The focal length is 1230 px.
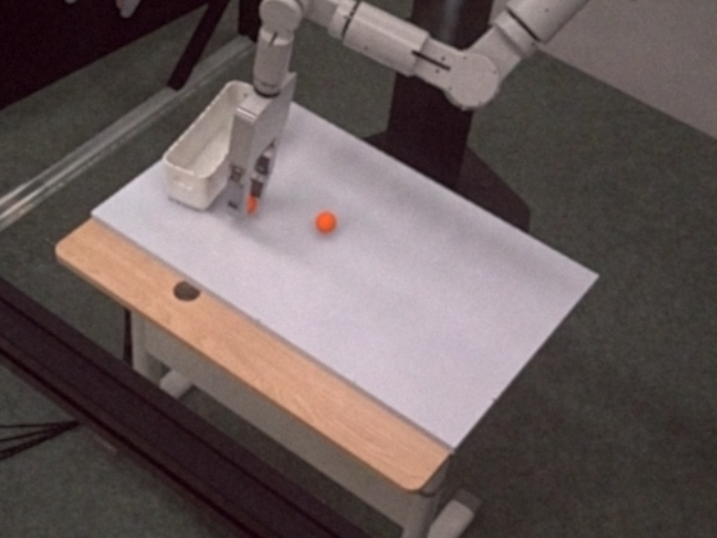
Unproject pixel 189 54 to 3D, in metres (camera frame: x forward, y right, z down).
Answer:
(3.477, -0.479, -0.606)

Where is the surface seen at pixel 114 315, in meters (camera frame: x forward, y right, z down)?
(2.983, -0.594, 0.113)

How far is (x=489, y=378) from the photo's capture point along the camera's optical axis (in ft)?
6.899

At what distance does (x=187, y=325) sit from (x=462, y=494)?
872 millimetres

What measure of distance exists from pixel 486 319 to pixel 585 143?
5.104 ft

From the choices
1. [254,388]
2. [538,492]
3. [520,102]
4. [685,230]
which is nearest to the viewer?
[254,388]

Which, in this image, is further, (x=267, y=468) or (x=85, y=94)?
(x=85, y=94)

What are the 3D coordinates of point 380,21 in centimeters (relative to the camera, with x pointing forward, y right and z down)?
(195.3, 3.5, -39.3)

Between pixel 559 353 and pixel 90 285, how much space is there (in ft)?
3.872

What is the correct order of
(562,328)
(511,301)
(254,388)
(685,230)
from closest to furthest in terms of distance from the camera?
(254,388) → (511,301) → (562,328) → (685,230)

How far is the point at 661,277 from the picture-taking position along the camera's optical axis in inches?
128.89

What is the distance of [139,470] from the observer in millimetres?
2695

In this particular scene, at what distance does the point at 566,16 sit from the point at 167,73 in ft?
6.135

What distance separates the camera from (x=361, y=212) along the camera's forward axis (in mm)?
2341

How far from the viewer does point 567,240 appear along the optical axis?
131.10 inches

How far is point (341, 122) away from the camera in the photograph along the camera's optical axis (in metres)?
3.556

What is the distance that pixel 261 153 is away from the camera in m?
2.145

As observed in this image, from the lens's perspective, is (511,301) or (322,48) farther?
(322,48)

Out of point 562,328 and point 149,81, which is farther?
point 149,81

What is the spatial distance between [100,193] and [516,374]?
1.538 meters

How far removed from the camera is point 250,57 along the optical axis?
3.712 meters

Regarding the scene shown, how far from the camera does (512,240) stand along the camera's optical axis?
233.4cm

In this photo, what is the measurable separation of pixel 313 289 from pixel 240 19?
168.5 centimetres
